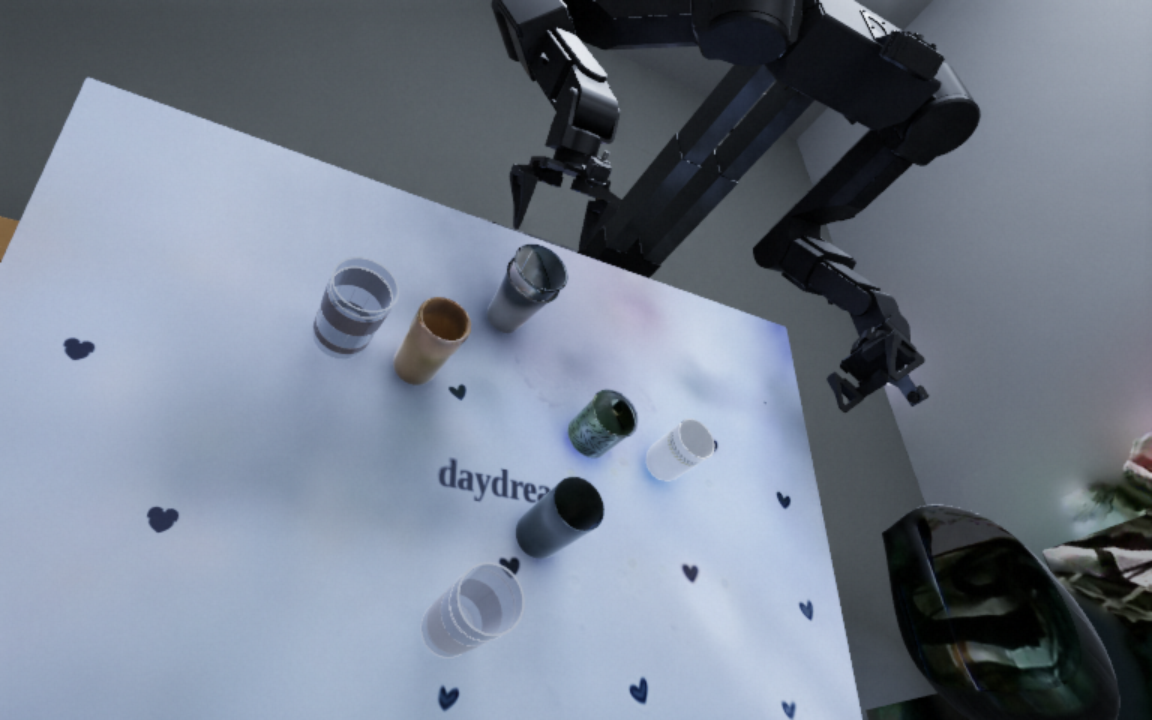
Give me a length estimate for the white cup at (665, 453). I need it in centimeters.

10.5 centimeters

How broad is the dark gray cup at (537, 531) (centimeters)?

6.3 centimeters

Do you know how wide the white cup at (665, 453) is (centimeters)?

6.3 centimeters

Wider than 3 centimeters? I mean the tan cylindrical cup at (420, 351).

yes

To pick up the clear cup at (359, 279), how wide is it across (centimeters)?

7.4 centimeters

